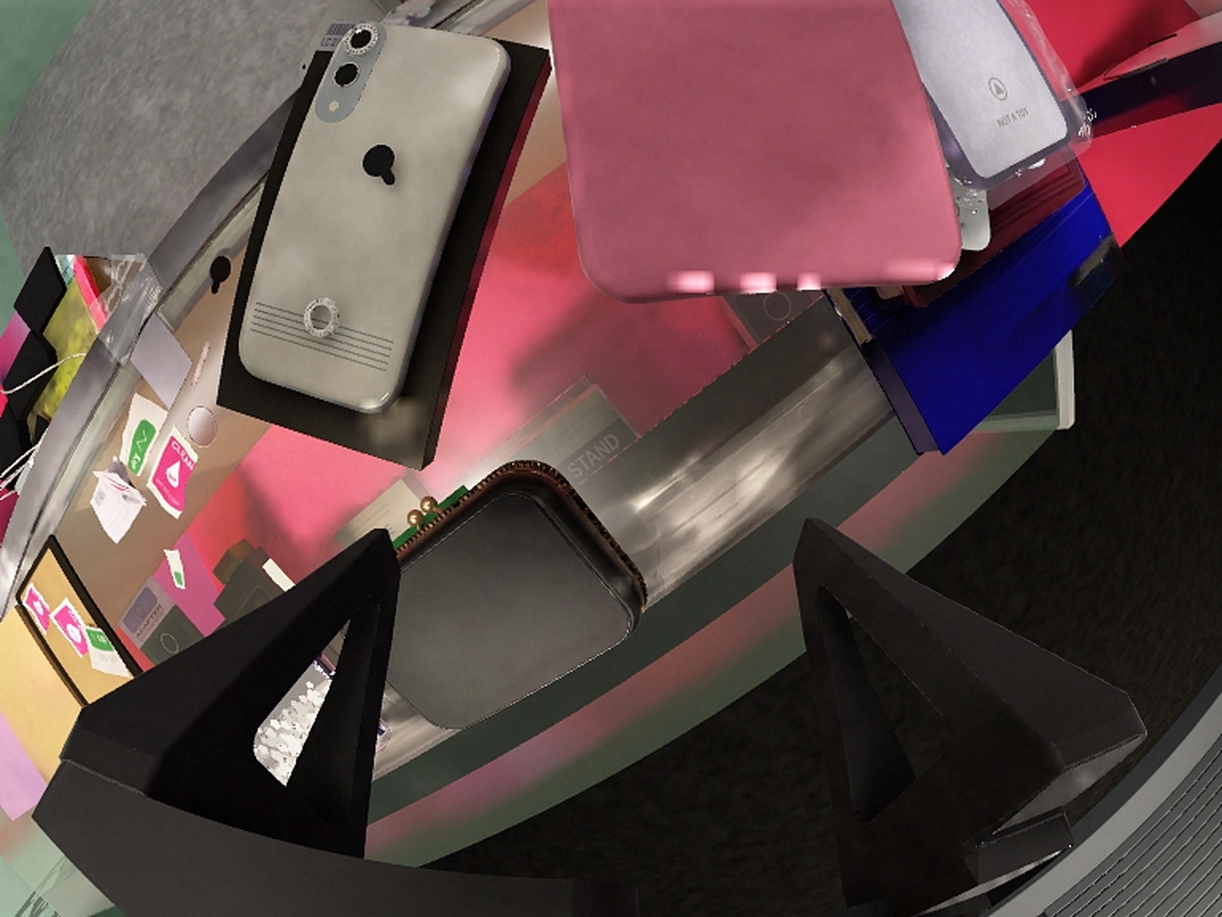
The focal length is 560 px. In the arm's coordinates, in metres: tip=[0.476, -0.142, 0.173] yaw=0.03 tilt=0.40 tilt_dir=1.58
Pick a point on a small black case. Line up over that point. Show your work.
Small black case: at (554, 588)
Spot straight below the gripper: (593, 447)
Gap right in the image: about -0.014 m
Gap up in the image: about -0.044 m
Image right, in the arm's axes = (cos(yaw), sin(yaw)) = (cos(0.03), sin(0.03)) = (1.000, 0.030)
Image up, in the arm's axes = (-sin(yaw), cos(yaw)) = (-0.030, 1.000)
Move = gap right * image right + gap up * image up = -0.014 * (1.000, 0.030) + (-0.044) * (-0.030, 1.000) = (-0.013, -0.044) m
Target = tip + move = (0.476, -0.142) + (-0.013, -0.044) = (0.463, -0.186) m
Length of the move = sqrt((-0.013)^2 + (-0.044)^2) = 0.046 m
Already lined up (within 0.02 m)? 0.046 >= 0.02, so no
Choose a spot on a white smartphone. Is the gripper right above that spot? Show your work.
White smartphone: at (393, 99)
Spot straight below the gripper: (593, 447)
Gap right in the image: about -0.072 m
Gap up in the image: about 0.136 m
Image right, in the arm's axes = (cos(yaw), sin(yaw)) = (cos(0.03), sin(0.03)) = (1.000, 0.030)
Image up, in the arm's axes = (-sin(yaw), cos(yaw)) = (-0.030, 1.000)
Move = gap right * image right + gap up * image up = -0.072 * (1.000, 0.030) + 0.136 * (-0.030, 1.000) = (-0.076, 0.134) m
Target = tip + move = (0.476, -0.142) + (-0.076, 0.134) = (0.400, -0.008) m
Length of the move = sqrt((-0.076)^2 + 0.134^2) = 0.154 m
Lined up (within 0.02 m)? 0.154 >= 0.02, so no
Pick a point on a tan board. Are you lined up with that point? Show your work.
Tan board: at (81, 675)
Spot straight below the gripper: (593, 447)
Gap right in the image: about -0.358 m
Gap up in the image: about -0.153 m
Image right, in the arm's axes = (cos(yaw), sin(yaw)) = (cos(0.03), sin(0.03)) = (1.000, 0.030)
Image up, in the arm's axes = (-sin(yaw), cos(yaw)) = (-0.030, 1.000)
Move = gap right * image right + gap up * image up = -0.358 * (1.000, 0.030) + (-0.153) * (-0.030, 1.000) = (-0.353, -0.164) m
Target = tip + move = (0.476, -0.142) + (-0.353, -0.164) = (0.123, -0.306) m
Length of the move = sqrt((-0.353)^2 + (-0.164)^2) = 0.389 m
Lined up (within 0.02 m)? 0.389 >= 0.02, so no
